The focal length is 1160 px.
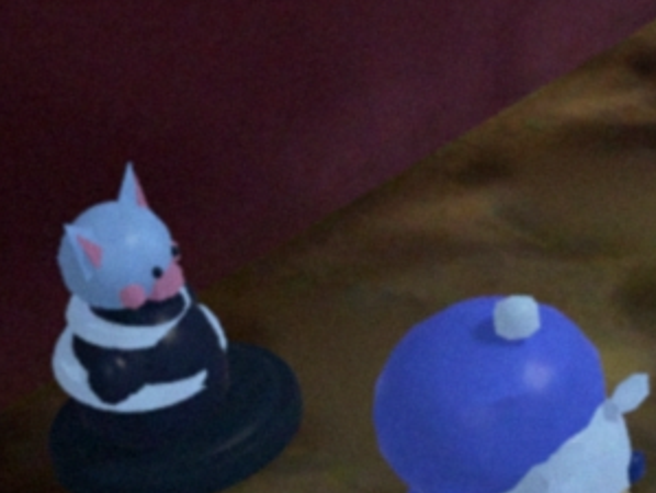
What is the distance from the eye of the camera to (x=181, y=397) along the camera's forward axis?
0.624 ft

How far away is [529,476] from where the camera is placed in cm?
12.2

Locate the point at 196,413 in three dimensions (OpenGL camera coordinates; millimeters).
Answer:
(-22, -28, -194)

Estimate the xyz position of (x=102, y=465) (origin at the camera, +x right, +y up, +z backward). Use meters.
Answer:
(-0.037, -0.037, -0.197)

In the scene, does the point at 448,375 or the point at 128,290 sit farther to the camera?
the point at 128,290

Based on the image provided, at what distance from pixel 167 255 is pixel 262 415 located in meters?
0.033

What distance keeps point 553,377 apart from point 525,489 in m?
0.012

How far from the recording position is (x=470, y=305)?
0.434 ft

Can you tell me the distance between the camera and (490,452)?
0.394ft

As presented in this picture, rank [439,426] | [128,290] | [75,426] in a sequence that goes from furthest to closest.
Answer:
[75,426] > [128,290] > [439,426]

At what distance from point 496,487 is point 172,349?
0.081m

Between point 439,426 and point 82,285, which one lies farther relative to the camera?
point 82,285

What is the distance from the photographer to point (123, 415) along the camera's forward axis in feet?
0.625

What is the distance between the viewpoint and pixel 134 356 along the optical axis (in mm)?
189

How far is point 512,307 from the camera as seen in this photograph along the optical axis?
12.3 centimetres

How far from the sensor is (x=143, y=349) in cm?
18.9
